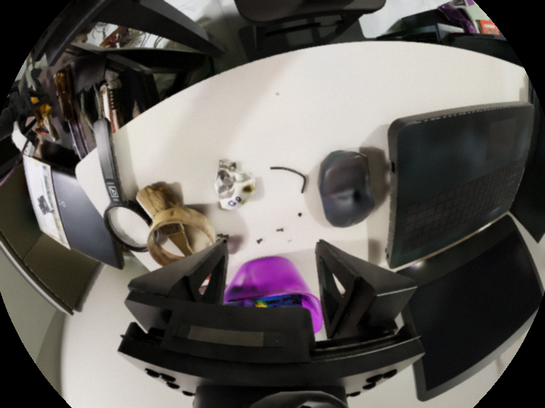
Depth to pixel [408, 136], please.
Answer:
0.157 m
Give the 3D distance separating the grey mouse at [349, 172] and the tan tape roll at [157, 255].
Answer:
0.258 m
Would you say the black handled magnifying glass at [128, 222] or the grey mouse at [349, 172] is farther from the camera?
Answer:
the black handled magnifying glass
